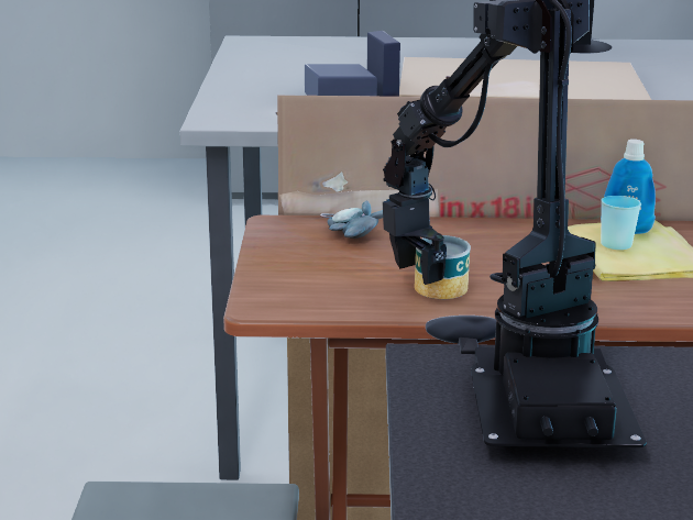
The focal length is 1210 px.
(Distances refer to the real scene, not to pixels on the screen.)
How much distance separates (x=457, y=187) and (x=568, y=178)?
6.08 inches

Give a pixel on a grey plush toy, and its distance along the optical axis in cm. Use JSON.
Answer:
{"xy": [353, 227], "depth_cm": 160.7}

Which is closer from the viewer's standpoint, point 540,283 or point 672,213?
point 540,283

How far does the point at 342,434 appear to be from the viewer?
1.68 meters

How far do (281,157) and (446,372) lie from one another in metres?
0.53

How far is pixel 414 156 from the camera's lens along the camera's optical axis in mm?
1418

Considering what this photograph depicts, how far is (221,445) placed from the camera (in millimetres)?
2401

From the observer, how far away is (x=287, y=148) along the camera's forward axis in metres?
1.68

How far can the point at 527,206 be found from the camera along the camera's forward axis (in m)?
1.70

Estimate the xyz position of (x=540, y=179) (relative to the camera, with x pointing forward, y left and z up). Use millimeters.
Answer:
(1179, -189, 78)

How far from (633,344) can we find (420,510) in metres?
0.51

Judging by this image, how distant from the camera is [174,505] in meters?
1.75

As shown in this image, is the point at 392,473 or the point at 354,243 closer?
the point at 392,473

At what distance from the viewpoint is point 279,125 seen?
167.5 centimetres

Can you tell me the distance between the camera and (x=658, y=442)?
114.8cm

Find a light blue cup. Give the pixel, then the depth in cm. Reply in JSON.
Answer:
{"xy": [616, 209], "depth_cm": 154.6}

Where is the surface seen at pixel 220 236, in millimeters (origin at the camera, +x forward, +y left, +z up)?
(2226, 231, 42)

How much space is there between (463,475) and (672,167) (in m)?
0.75

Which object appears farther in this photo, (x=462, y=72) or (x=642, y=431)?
(x=462, y=72)
